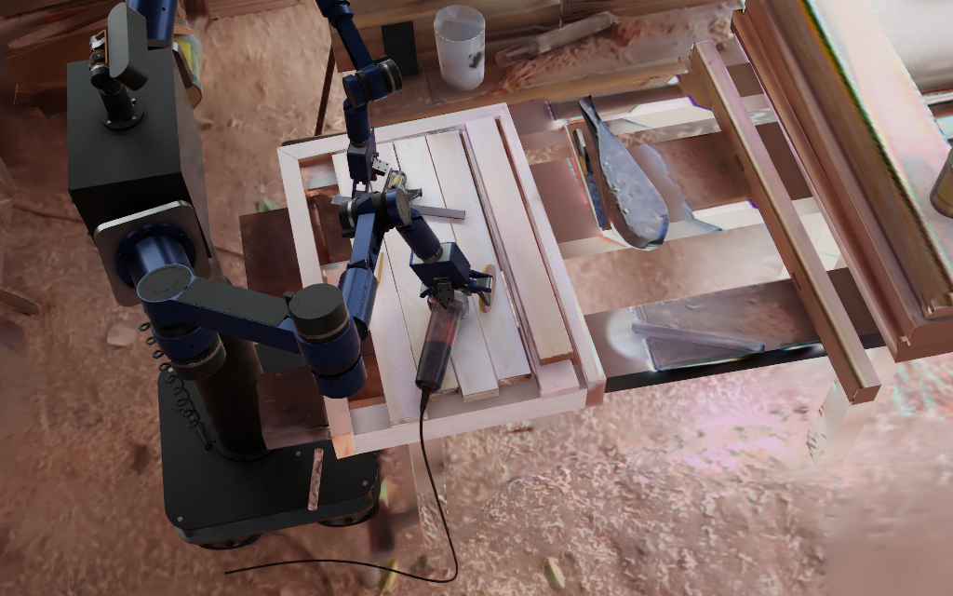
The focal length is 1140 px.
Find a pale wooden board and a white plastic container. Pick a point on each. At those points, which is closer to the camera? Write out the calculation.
Pale wooden board: pixel (491, 152), depth ≈ 256.9 cm
White plastic container: pixel (463, 65), depth ≈ 288.6 cm
Depths: 256.9 < 288.6
Closer: pale wooden board
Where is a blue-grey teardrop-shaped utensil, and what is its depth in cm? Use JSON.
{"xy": [627, 184], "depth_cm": 260.8}
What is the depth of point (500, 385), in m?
2.291
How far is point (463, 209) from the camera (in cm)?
251.7
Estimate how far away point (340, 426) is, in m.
2.237
